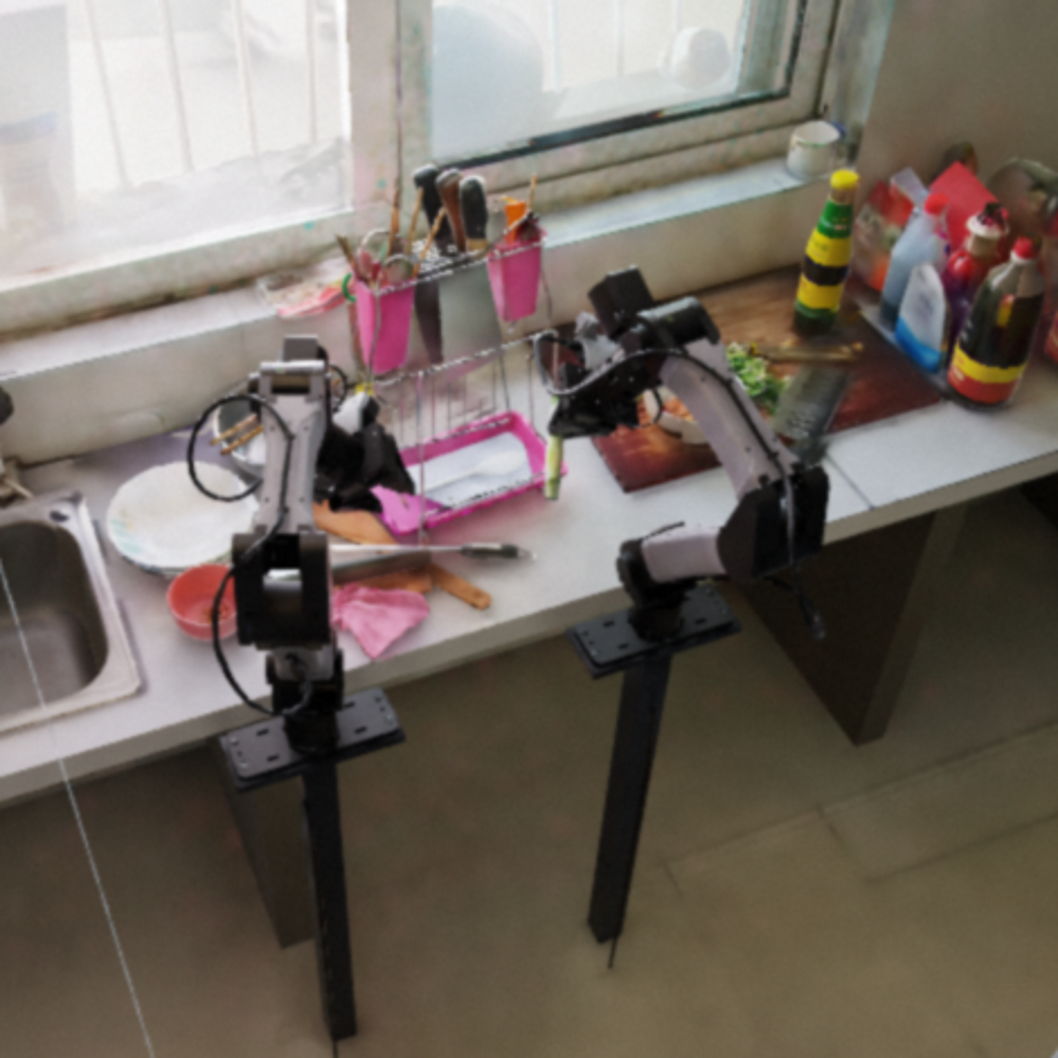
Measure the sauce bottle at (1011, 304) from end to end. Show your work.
Actual span: about 27.0 cm
Edges: (969, 404), (1040, 236)
Span in the image = sqrt((1040 - 969)^2 + (404 - 236)^2) = 182 px
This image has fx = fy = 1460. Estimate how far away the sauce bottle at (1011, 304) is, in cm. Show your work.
Depth = focal length * actual span / span in the image = 1460 * 27.0 / 182 = 216.6 cm
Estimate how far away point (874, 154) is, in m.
2.306
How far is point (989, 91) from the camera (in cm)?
230.5
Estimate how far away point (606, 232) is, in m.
2.217
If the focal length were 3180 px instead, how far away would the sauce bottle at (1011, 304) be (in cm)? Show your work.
Depth = focal length * actual span / span in the image = 3180 * 27.0 / 182 = 471.8 cm
